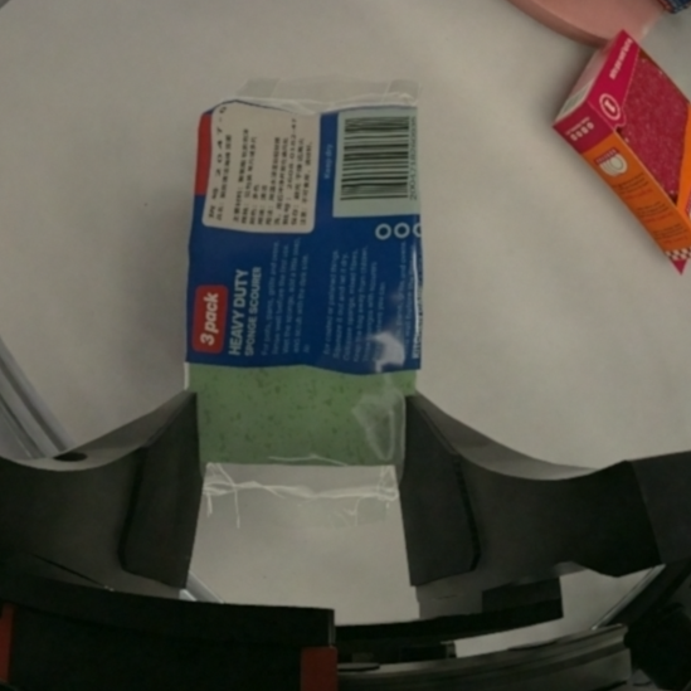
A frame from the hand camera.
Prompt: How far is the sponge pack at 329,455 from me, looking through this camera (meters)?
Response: 0.125

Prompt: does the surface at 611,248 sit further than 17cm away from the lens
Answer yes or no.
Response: Yes.

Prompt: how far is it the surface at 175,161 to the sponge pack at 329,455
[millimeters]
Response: 179

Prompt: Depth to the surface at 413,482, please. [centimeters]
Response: 11.8

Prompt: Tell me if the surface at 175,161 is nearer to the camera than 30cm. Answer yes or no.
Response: Yes.

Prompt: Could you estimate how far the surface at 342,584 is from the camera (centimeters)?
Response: 23.0

